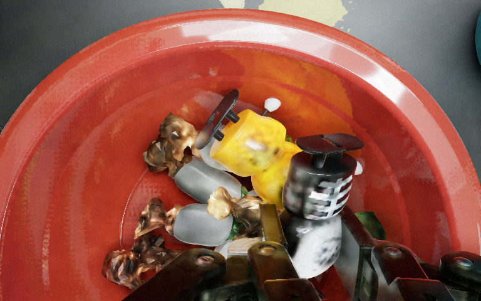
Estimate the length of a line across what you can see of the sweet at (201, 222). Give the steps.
Real size ≈ 4.2 cm
Edges: (139, 217), (239, 226)
Size in pixels = √((239 - 139)² + (226 - 217)²) = 100 px
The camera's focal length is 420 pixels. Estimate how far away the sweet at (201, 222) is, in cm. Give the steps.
Distance = focal length · real size / size in pixels = 420 · 4.2 / 100 = 17.6 cm
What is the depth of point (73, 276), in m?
0.166
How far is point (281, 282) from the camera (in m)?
0.099
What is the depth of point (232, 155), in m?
0.156
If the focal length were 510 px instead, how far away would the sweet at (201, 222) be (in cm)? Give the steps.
Distance = focal length · real size / size in pixels = 510 · 4.2 / 100 = 21.4 cm
